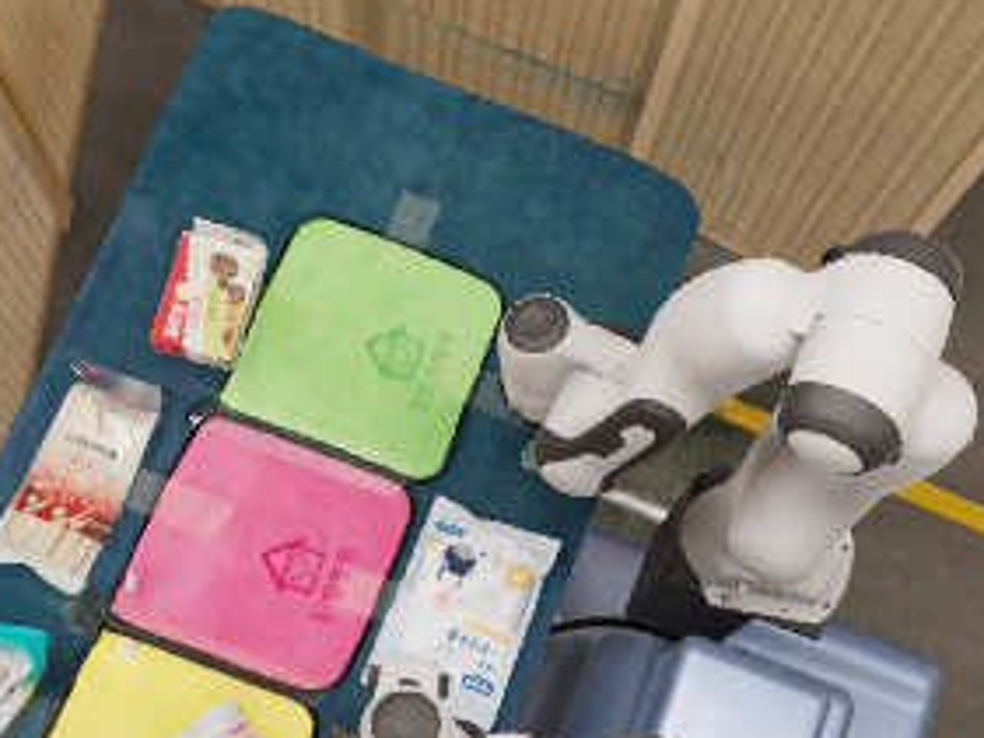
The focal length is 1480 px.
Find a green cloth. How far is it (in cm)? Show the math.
Pixel: (337, 320)
Edge pixels: (263, 283), (486, 365)
Apparent size = sqrt((486 - 263)^2 + (365 - 283)^2) = 238 px
True size ≈ 30.4 cm
Distance = focal length * true size / apparent size = 1480 * 30.4 / 238 = 189.0 cm
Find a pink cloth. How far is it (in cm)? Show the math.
Pixel: (288, 550)
Edge pixels: (131, 489), (395, 592)
Apparent size = sqrt((395 - 131)^2 + (592 - 489)^2) = 283 px
True size ≈ 34.7 cm
Distance = focal length * true size / apparent size = 1480 * 34.7 / 283 = 181.5 cm
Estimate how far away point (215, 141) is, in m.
1.939
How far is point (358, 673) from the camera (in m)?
1.804
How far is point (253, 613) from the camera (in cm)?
180.1
